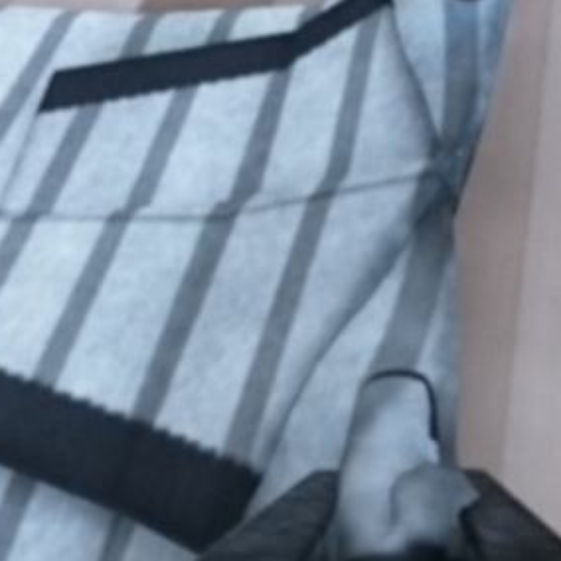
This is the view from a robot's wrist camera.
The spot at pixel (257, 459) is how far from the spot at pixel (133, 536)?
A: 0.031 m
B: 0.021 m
A

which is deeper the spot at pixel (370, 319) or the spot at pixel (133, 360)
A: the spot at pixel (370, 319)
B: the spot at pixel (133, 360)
B

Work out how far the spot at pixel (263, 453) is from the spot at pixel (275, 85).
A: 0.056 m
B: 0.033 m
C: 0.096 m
C

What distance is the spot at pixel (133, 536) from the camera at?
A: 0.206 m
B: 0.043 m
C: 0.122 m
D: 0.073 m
C

